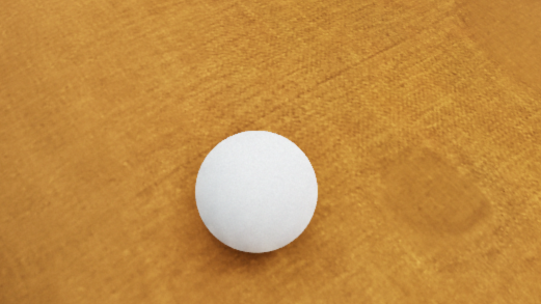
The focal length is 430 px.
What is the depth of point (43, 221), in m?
0.152
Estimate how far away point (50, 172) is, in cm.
16.0
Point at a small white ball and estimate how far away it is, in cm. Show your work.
Location: (248, 215)
Endpoints: (256, 130), (256, 253)
Apparent size = 253 - 130 = 123 px
Physical size: about 3.5 cm
Distance from the camera = focal length * physical size / apparent size = 430 * 3.5 / 123 = 12.2 cm
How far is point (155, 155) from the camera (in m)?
0.161
